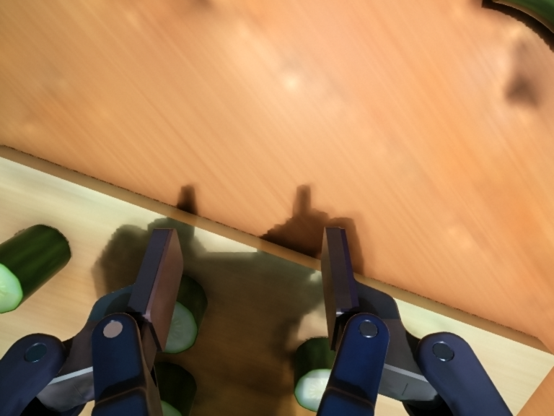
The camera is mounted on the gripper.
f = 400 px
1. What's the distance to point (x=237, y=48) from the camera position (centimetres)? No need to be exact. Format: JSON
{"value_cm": 19}
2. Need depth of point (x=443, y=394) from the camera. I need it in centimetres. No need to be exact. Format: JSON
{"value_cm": 10}
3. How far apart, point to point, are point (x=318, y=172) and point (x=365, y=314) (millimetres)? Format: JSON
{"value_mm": 111}
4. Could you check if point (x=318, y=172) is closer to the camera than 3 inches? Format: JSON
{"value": false}
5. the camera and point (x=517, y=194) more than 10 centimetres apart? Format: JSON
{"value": true}
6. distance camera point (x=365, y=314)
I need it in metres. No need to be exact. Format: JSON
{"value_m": 0.11}
